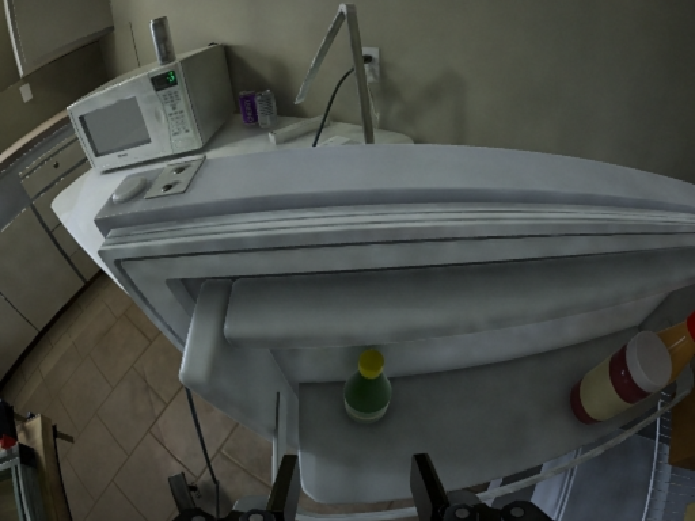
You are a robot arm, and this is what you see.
Prompt: What's the depth of the white microwave at (133,133) in this frame (mm)?
Response: Estimated at 747 millimetres.

Prompt: Figure out the depth difference between the silver can at (164,45) and the closer green bottle at (373,384)
Use mm.
Response: 395 millimetres farther.

Prompt: If you measured straight from the silver can at (164,45) to the jar at (614,391) with a ruler, what would you get (mm)?
Response: 1190 millimetres or so.

Prompt: What is the distance between the camera and the white power strip at (295,132) (mm)?
Response: Maybe 840 millimetres.

Prompt: Is it the point at (326,254) or the folding desk lamp at (350,16) that's farther from the camera?
Response: I think the folding desk lamp at (350,16).

Prompt: Which of the jar at (614,391) and the point at (75,451) is the camera farther from?
Response: That's the point at (75,451).

Prompt: Looking at this photo, what's the depth of the point at (577,505) (mm)?
Response: The point at (577,505) sits about 432 millimetres away.

Prompt: Let me check the distance from the point at (577,505) to the folding desk lamp at (350,16). Use mm.
Response: Around 1303 millimetres, point to point.

